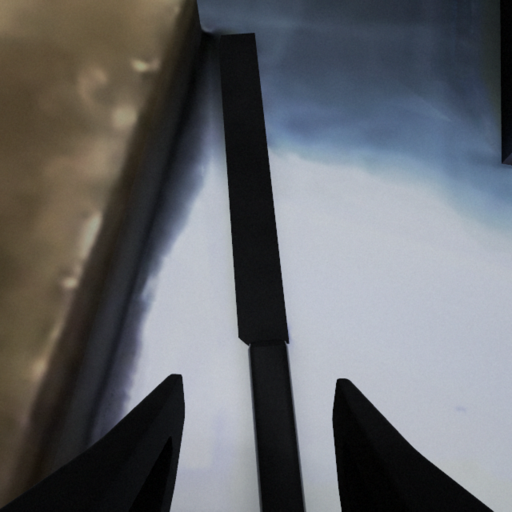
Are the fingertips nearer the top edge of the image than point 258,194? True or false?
False.

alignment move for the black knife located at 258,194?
Left by 4 millimetres; up by 9 millimetres.

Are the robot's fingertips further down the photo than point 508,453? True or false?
False.

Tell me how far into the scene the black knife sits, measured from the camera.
229 millimetres.

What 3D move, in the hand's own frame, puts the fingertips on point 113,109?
Left by 74 millimetres; up by 54 millimetres; forward by 132 millimetres.

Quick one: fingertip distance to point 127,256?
111 millimetres.

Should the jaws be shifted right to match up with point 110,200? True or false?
False.

